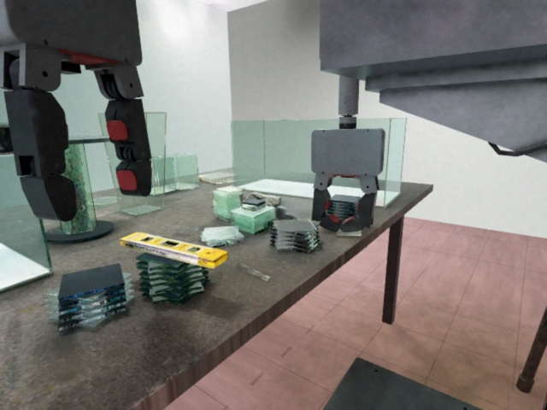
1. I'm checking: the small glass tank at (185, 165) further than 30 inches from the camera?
yes
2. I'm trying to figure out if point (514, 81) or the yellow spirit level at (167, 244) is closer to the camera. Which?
point (514, 81)
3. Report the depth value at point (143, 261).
~21.8 inches
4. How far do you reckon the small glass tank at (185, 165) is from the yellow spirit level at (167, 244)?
~36.7 inches
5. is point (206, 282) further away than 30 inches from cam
no
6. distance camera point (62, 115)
~14.0 inches
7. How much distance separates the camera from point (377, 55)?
~11.1 inches
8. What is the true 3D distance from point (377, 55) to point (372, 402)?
~29.1 inches
